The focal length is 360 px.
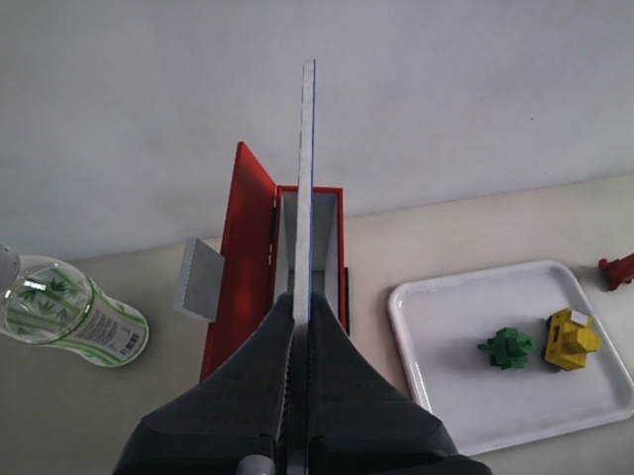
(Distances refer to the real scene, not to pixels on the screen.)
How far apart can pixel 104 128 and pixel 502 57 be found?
351mm

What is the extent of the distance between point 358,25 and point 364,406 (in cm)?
27.6

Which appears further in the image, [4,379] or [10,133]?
[4,379]

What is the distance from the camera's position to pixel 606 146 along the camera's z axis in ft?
1.61

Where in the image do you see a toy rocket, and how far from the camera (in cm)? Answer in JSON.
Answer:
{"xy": [626, 269], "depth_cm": 45.9}

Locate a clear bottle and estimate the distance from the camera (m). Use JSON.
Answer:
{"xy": [45, 316], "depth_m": 0.267}

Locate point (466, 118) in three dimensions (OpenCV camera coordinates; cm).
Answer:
(15.9, -12.7, 38.0)

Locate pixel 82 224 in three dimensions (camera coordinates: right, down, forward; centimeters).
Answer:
(-26.8, -1.5, 40.8)

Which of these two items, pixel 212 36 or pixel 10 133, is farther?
pixel 10 133

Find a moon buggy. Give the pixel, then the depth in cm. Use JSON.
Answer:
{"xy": [571, 329], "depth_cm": 41.2}

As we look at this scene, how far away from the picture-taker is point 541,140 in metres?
0.44

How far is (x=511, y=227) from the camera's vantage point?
1.718 ft

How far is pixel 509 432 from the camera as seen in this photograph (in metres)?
0.39

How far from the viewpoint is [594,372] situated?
42.9 cm

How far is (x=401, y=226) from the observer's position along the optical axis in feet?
1.70

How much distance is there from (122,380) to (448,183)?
0.48 meters

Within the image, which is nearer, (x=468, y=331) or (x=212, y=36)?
(x=212, y=36)

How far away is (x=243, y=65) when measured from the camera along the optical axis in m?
0.27

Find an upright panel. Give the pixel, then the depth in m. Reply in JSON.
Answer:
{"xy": [293, 455], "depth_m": 0.089}

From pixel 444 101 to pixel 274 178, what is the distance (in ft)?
0.64

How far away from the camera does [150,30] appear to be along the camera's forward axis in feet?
0.78
